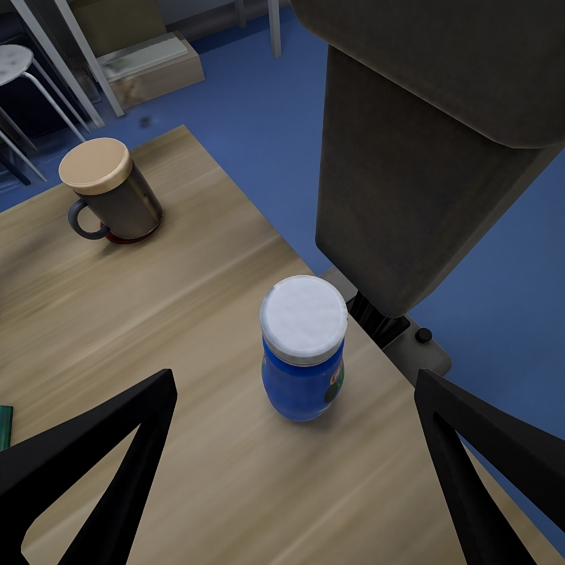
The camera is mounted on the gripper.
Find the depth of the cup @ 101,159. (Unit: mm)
Around 355 millimetres.
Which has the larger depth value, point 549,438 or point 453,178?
Point 453,178, by depth.
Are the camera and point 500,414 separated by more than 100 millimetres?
No.
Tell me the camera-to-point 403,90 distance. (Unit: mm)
I'd estimate 189 millimetres.
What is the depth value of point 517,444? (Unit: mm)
Somewhere near 61 millimetres.
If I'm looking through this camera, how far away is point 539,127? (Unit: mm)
Point 539,127 sits about 121 millimetres away.
